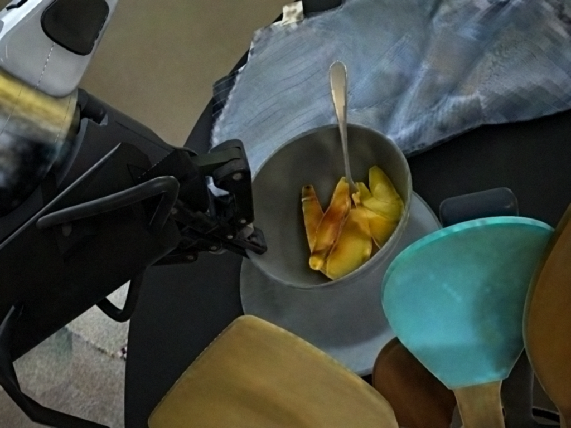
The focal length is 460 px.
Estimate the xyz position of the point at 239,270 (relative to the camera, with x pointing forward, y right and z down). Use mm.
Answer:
(494, -50, 61)

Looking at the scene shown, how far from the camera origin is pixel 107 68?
100.6 cm

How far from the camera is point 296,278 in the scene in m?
0.37

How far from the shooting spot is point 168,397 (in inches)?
6.58

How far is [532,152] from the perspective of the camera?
41.6 centimetres

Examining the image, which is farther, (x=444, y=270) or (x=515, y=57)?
(x=515, y=57)

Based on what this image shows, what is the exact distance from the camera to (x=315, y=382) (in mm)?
180

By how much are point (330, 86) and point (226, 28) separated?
743mm

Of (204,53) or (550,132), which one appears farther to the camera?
(204,53)

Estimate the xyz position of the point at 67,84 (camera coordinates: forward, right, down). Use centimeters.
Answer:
(20.4, -9.8, -5.8)

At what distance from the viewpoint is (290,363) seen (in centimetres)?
17.4

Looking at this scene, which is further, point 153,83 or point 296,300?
point 153,83

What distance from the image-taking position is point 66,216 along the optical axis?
157mm

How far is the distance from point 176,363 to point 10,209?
311mm

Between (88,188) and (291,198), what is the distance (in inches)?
9.91

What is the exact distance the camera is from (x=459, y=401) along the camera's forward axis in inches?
7.61

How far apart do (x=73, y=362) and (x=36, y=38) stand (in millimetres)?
1581

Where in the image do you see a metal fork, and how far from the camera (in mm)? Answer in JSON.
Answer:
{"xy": [337, 73], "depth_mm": 350}
